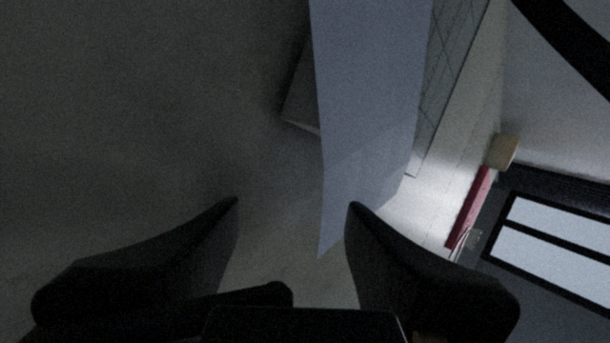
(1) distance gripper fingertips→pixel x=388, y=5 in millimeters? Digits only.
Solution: 113
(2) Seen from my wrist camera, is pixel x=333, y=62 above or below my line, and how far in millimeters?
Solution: up 70
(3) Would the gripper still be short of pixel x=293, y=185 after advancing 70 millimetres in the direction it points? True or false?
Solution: False
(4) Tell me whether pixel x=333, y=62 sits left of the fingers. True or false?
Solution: False
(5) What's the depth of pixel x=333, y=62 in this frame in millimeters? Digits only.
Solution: 103
